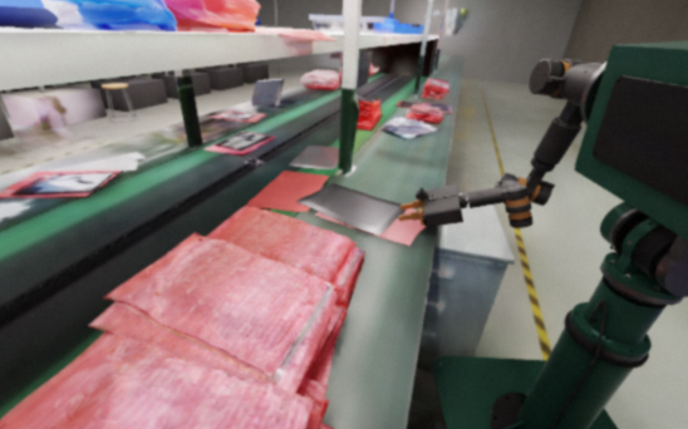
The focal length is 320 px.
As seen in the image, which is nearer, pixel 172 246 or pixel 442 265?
pixel 172 246

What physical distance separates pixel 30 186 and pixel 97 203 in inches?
10.40

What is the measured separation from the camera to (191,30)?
52.0 cm

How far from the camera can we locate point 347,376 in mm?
516

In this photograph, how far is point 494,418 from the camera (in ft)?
3.194

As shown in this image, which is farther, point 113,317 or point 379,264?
point 379,264

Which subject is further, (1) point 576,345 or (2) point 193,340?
(1) point 576,345

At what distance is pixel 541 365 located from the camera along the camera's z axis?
1.135m

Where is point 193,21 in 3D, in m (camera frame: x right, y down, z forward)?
(-0.253, -0.324, 0.523)

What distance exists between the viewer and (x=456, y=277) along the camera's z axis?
1110 mm

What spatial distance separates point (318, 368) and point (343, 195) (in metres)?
0.602

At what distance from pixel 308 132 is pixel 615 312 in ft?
4.691

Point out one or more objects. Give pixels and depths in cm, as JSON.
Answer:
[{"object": "dark grey pouch", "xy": [342, 205], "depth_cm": 97.0}, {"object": "flat pink sheet", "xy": [397, 230], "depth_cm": 87.8}, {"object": "pinkish-red padded pouch", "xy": [215, 296], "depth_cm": 46.8}, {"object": "white slip", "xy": [8, 213], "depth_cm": 86.3}]

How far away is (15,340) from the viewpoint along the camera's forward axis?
53.3cm

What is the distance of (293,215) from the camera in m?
0.929

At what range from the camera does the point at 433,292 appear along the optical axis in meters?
1.162

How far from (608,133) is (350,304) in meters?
0.571

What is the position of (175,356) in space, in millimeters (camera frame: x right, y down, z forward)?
(-213, 179, 409)
